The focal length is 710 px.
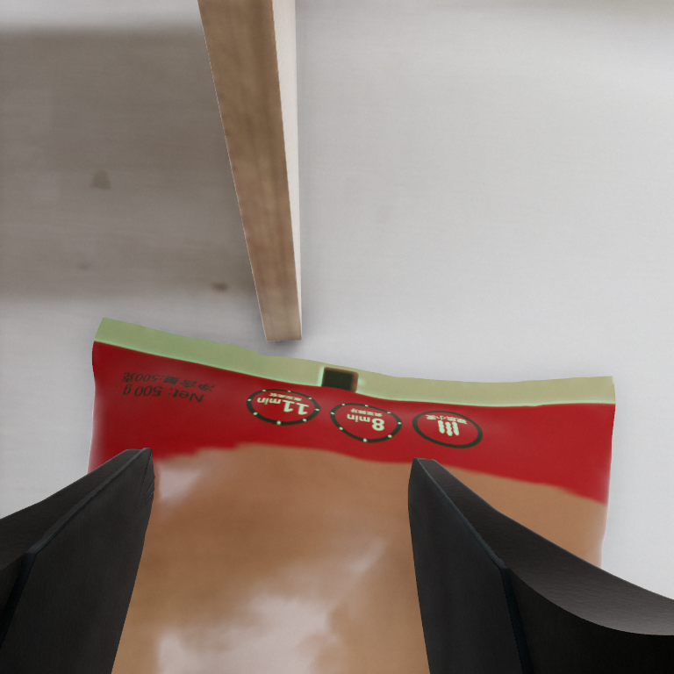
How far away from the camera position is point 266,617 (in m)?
0.176

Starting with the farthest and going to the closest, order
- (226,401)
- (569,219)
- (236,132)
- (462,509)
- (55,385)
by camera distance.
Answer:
1. (569,219)
2. (55,385)
3. (226,401)
4. (236,132)
5. (462,509)

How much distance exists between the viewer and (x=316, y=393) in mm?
229

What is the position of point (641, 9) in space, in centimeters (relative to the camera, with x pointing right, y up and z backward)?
(15.1, 16.2, -35.1)

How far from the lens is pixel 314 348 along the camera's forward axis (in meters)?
0.274

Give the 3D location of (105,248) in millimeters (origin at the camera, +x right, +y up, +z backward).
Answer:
(-95, 36, -292)

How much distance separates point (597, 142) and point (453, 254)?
0.295 feet

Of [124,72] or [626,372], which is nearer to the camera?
[626,372]

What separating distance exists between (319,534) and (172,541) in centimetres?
4.0

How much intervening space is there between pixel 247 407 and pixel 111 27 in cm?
22.8

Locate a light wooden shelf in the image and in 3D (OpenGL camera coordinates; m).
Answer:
(265, 33), at (-0.014, 0.059, -0.139)

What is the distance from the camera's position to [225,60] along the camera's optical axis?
14.5 cm

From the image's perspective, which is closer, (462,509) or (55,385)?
(462,509)

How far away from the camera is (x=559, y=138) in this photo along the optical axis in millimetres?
318

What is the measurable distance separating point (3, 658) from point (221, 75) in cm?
11.5

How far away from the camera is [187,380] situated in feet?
0.742

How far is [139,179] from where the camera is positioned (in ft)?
1.004

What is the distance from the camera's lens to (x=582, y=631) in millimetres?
65
